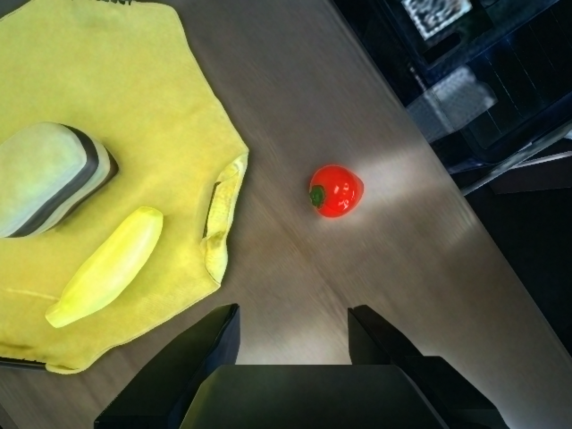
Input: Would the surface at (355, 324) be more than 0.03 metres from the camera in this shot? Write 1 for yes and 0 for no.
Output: 1
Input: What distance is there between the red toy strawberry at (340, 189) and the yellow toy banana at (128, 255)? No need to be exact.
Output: 16 centimetres
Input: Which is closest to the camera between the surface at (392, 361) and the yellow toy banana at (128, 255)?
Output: the surface at (392, 361)
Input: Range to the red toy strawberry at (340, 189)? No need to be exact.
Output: 11 centimetres
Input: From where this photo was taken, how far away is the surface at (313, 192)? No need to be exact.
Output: 13 centimetres
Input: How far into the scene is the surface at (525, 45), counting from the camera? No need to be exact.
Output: 14 centimetres
